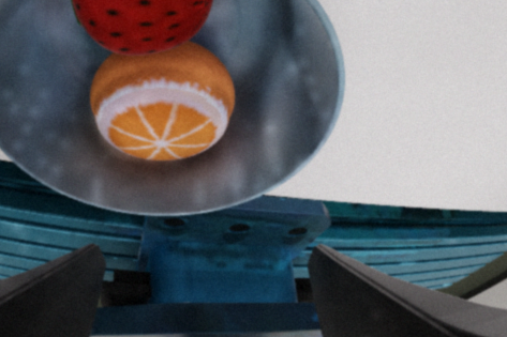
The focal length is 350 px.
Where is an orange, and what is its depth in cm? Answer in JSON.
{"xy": [163, 104], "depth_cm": 11.4}
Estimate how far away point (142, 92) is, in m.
0.11
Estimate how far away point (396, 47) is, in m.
0.15
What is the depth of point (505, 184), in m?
0.26
